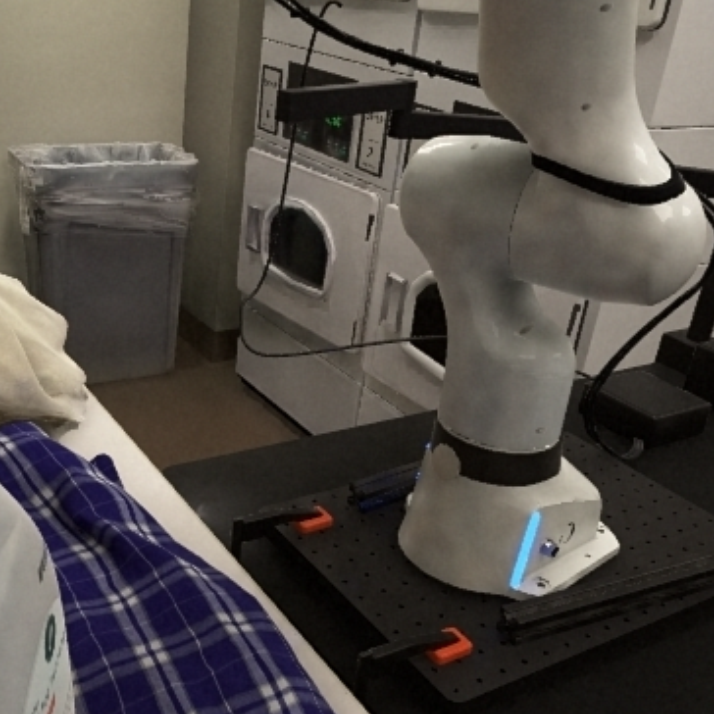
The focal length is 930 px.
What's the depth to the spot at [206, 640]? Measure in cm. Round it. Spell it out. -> sixty-seven centimetres
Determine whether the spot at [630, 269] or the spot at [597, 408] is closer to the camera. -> the spot at [630, 269]
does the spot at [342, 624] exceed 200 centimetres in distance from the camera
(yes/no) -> no
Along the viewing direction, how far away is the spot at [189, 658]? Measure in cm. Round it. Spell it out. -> sixty-five centimetres
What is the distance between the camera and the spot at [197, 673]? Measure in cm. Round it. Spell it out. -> sixty-four centimetres
